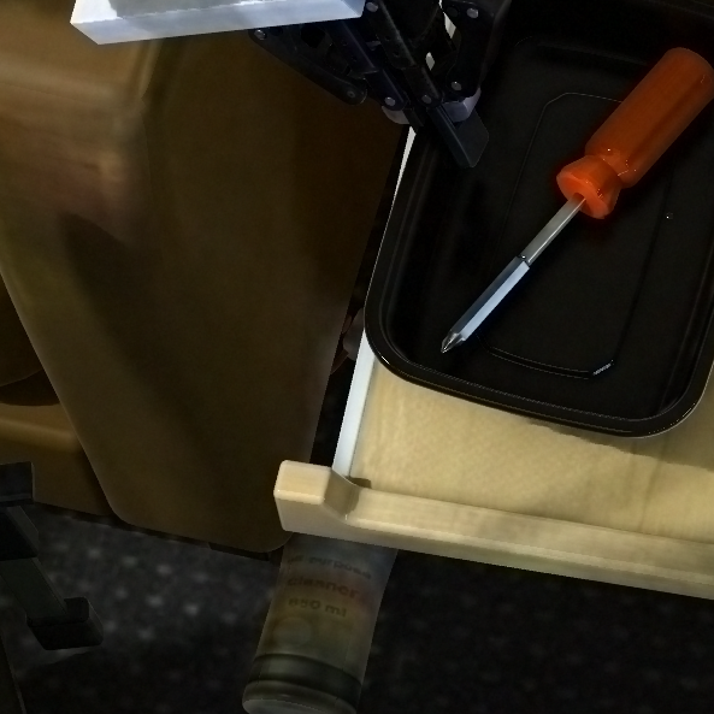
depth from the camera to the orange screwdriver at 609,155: 1.187 metres
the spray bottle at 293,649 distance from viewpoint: 1.814 metres
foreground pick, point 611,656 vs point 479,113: point 479,113
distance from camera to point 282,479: 1.162 metres
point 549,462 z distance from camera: 1.179 metres
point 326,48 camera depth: 1.179 metres
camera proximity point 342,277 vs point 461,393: point 461,393
